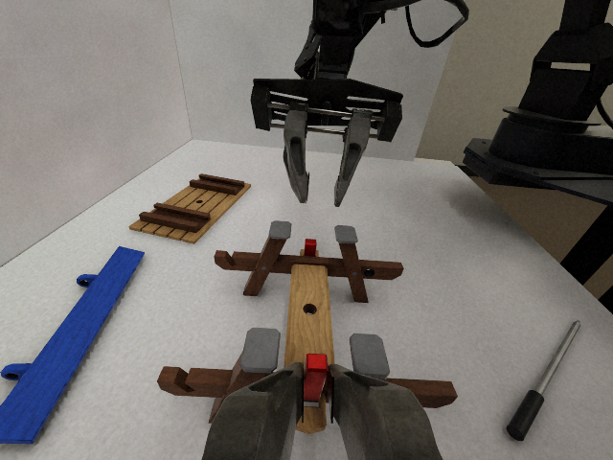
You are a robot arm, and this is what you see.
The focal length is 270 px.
The additional distance from the camera to the surface at (173,178), beyond the surface at (133,424), is 325 mm.
The additional distance from the camera to the slatted board seen at (191,202), beyond the rod seen at (523,420), is 235 mm.
The additional distance from the camera to the surface at (392,80), beyond the trestle seen at (263,260), is 342 mm.
The estimated depth of the surface at (3,193) from the camera is 294 mm.
The depth of the surface at (253,62) is 604 mm.
In camera coordinates, the surface at (35,43) has a depth of 311 mm.
The surface at (177,363) appears at a camera distance of 227 mm.
